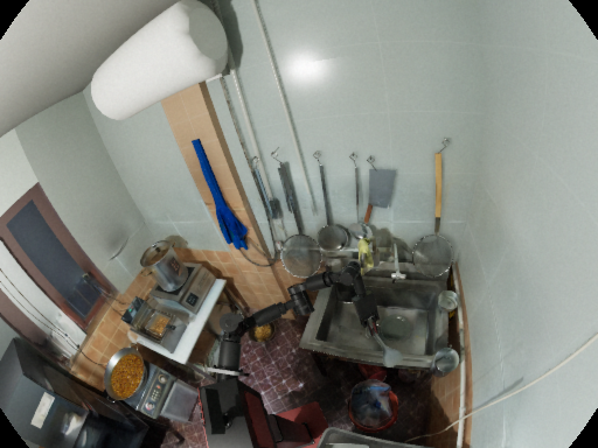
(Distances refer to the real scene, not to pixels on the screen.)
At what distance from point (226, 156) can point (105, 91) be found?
73.2cm

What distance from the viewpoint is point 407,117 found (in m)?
0.890

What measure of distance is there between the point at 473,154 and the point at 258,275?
1653 millimetres

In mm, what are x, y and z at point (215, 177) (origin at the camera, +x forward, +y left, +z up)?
(1308, 477, 263)

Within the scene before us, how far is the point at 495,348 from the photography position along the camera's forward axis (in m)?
0.611

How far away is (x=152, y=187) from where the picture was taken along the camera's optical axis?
1626 millimetres

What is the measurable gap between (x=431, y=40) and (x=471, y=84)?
0.801 ft

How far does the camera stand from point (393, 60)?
753mm

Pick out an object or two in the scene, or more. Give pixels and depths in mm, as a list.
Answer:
- round metal utensil (366,232): 1330 mm
- grey spatula (396,355): 896 mm
- wire strainer (428,264): 1290 mm
- wok (127,382): 1185 mm
- steel stockpot (165,265): 1578 mm

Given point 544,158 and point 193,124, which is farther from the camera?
point 193,124

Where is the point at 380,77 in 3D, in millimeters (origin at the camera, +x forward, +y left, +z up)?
(817, -329, 594)

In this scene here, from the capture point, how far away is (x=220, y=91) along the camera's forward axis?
1029 millimetres

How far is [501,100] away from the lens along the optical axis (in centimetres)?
57.1

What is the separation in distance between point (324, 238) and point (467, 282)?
0.873 m

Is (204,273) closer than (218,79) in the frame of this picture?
No

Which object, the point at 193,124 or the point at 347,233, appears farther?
the point at 347,233

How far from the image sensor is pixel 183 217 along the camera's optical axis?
5.721 feet

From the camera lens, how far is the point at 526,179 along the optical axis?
0.504 metres
